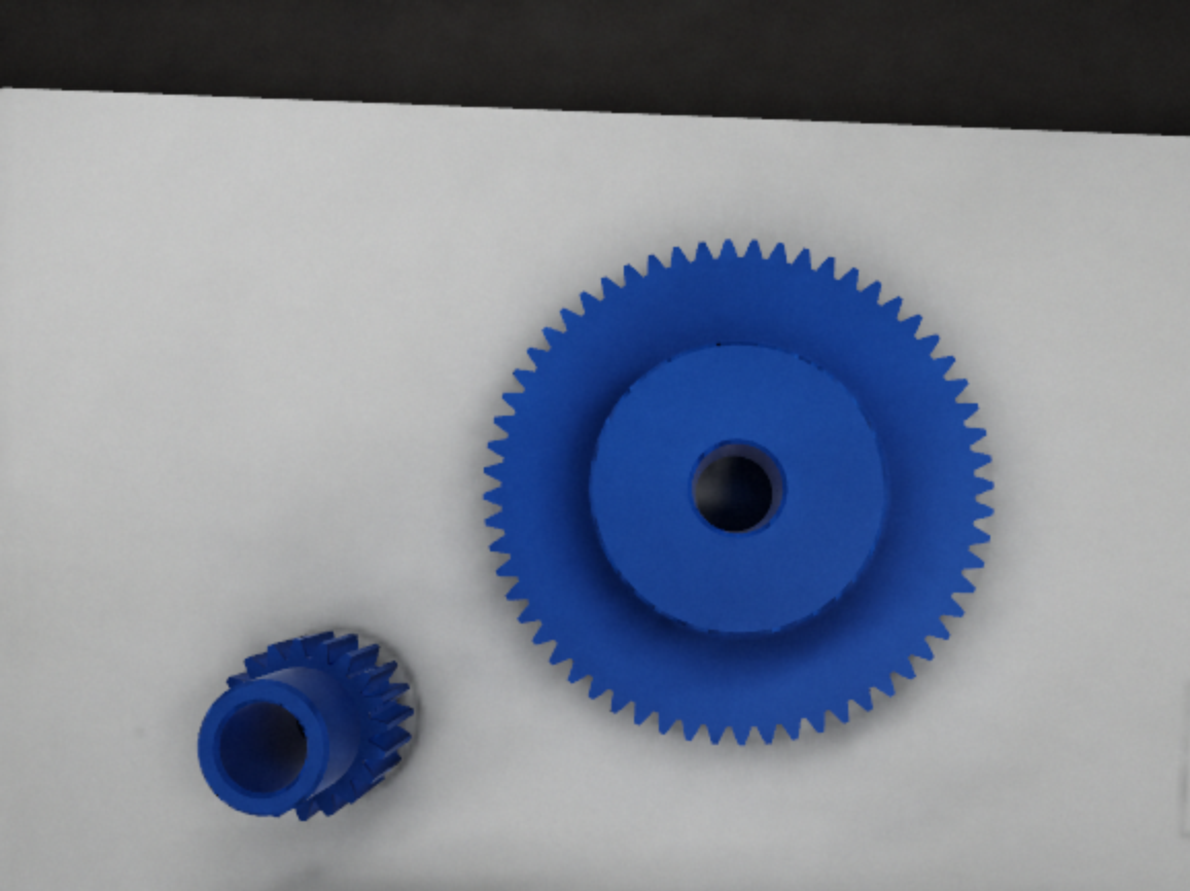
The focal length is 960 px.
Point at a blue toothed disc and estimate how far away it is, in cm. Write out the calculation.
Location: (904, 455)
Opposite edges: (490, 491), (987, 491)
Size in pixels = 987 - 490 = 497 px
True size ≈ 6.1 cm
Distance = focal length * true size / size in pixels = 960 * 6.1 / 497 = 11.8 cm
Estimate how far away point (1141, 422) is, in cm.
12.6
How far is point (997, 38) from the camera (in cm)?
13.7
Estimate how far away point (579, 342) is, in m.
0.12
